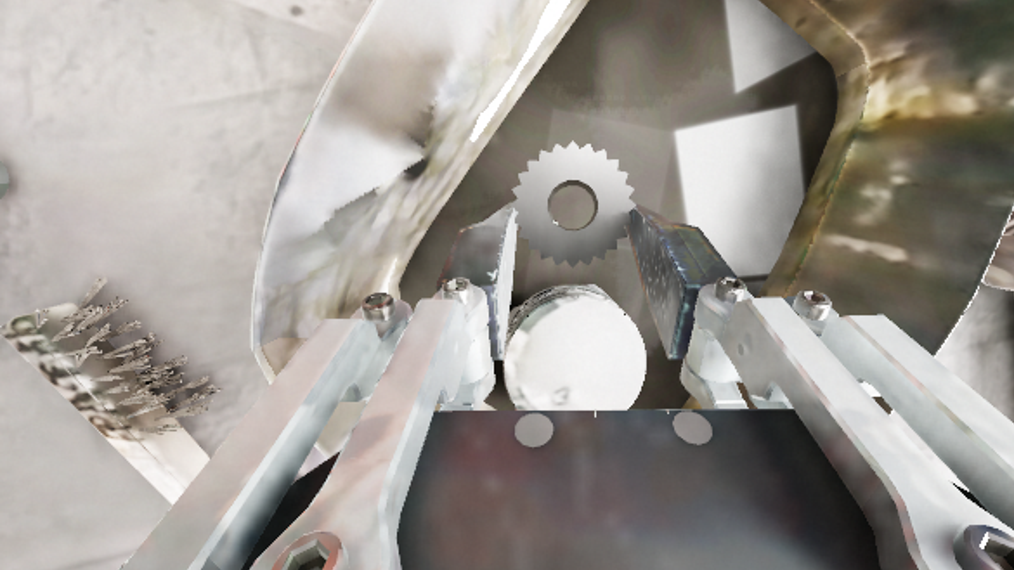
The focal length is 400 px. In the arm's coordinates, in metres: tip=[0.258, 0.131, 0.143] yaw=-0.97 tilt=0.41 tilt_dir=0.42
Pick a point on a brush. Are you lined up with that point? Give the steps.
Brush: at (97, 383)
Spot straight below the gripper: (552, 208)
Gap right in the image ≈ -0.215 m
Gap up in the image ≈ -0.082 m
Image right, in the arm's axes = (cos(yaw), sin(yaw)) = (cos(-0.97), sin(-0.97)) = (0.565, -0.825)
Image up, in the arm's axes = (-sin(yaw), cos(yaw)) = (0.825, 0.565)
Move = gap right × image right + gap up × image up = -0.215 × (0.565, -0.825) + (-0.082) × (0.825, 0.565) = (-0.189, 0.131) m
Target = tip + move = (0.258, 0.131) + (-0.189, 0.131) = (0.069, 0.262) m
Length of the move = √((-0.189)² + 0.131²) = 0.230 m
Lined up (within 0.02 m)? 0.230 ≥ 0.02, so no
